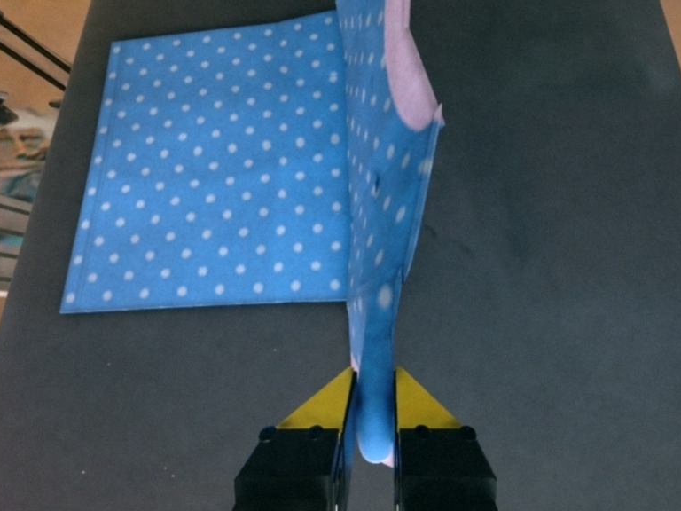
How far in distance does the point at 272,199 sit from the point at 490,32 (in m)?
0.302

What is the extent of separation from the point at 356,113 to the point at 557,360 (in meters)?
0.274

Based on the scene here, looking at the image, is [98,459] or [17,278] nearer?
[98,459]

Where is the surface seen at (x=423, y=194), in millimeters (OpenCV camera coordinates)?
(40, -28, 117)

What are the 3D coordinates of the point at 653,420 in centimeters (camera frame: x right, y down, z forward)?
(24.7, 13.1, 16.6)

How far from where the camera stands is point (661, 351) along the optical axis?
173 mm

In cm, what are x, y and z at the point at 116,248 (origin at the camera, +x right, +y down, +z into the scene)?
(-20.9, -0.6, 30.0)

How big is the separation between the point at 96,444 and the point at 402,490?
32.3 centimetres

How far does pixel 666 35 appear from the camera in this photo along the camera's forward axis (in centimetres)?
22.5

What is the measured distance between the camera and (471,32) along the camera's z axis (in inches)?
10.79

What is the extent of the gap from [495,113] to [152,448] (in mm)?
440

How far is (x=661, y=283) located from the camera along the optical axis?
0.182m

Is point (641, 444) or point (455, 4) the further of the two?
point (455, 4)

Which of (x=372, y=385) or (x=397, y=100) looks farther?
(x=397, y=100)

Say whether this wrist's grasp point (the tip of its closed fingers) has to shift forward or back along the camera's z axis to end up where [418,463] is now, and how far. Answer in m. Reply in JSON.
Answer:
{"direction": "back", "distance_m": 0.047}

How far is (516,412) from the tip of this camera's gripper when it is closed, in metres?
0.174

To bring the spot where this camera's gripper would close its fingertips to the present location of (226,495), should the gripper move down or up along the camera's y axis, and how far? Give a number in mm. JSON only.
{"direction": "down", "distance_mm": 138}

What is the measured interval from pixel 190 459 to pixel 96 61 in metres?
0.449

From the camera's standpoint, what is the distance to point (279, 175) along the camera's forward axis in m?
0.280

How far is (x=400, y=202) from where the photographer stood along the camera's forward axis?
13.5 cm

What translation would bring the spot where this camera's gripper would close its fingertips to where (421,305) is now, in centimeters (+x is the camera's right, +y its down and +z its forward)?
(6.0, -0.9, 12.7)

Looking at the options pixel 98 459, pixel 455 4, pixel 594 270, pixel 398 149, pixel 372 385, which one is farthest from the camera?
pixel 455 4

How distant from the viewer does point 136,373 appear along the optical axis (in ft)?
0.892

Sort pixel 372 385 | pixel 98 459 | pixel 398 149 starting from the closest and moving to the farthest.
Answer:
1. pixel 372 385
2. pixel 398 149
3. pixel 98 459

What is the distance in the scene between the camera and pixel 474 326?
21.2 cm

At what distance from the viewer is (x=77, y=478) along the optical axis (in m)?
0.263

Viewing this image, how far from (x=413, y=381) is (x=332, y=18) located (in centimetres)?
37.9
